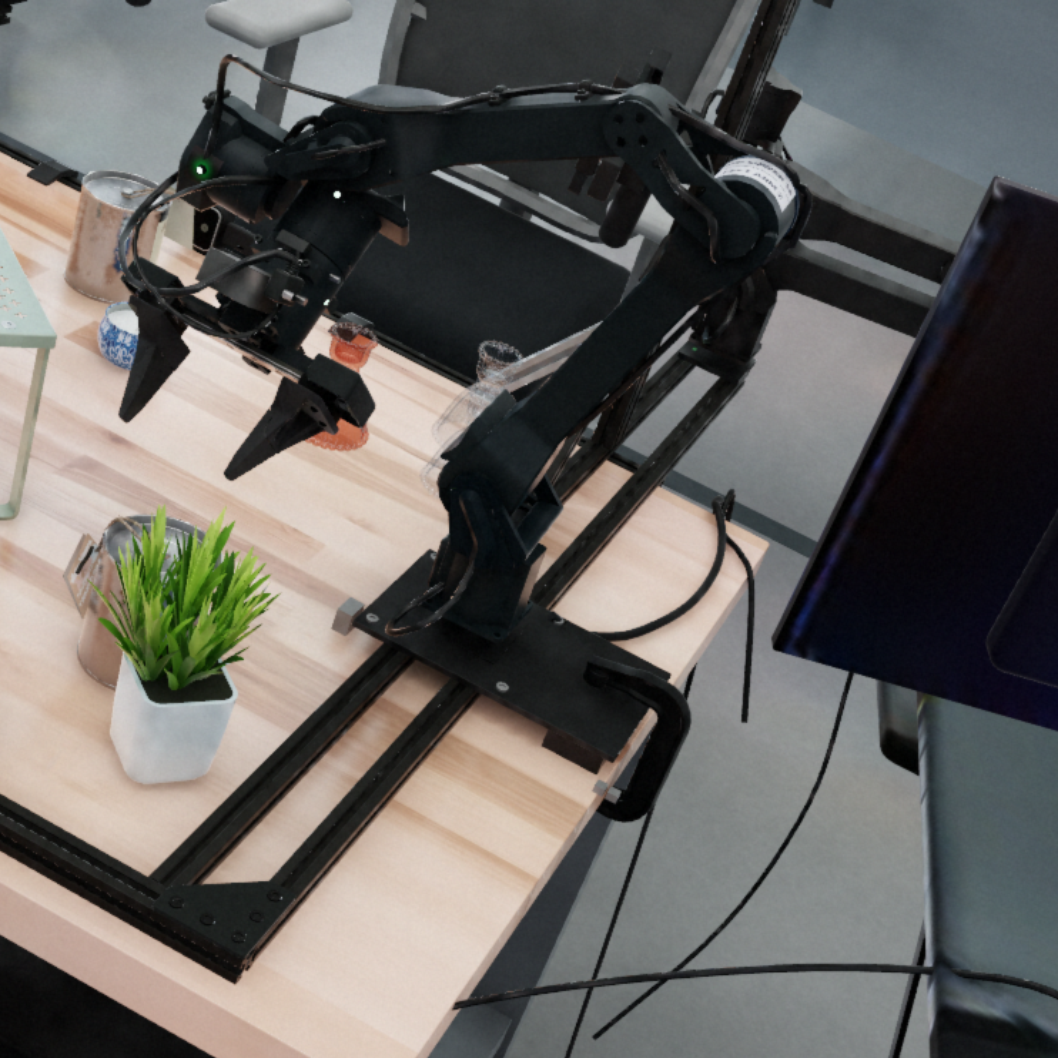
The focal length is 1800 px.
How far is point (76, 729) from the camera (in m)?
1.118
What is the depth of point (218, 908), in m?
1.005
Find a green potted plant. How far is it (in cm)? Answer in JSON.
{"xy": [149, 730], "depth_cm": 106.7}
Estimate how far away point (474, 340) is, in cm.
232.5
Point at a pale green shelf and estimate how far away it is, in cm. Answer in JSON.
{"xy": [44, 338], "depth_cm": 119.1}
